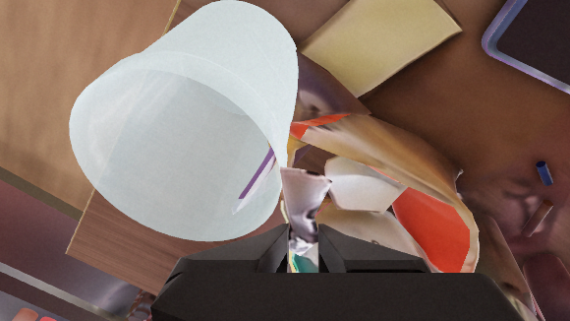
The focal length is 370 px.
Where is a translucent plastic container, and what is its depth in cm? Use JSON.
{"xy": [215, 120], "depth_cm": 33.1}
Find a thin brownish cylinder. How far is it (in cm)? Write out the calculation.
Position in the image: (544, 208)
Opposite edges: (523, 235), (549, 200)
Span in the image = sqrt((549 - 523)**2 + (235 - 200)**2) = 44 px
Physical span ~ 4.5 cm
Depth = focal length * physical span / span in the image = 370 * 4.5 / 44 = 37.8 cm
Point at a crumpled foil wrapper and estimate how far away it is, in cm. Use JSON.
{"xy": [299, 204], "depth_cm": 13.5}
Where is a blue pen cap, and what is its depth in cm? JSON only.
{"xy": [546, 173], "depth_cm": 33.6}
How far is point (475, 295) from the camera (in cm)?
7.1
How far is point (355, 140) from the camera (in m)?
0.268
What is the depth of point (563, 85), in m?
0.279
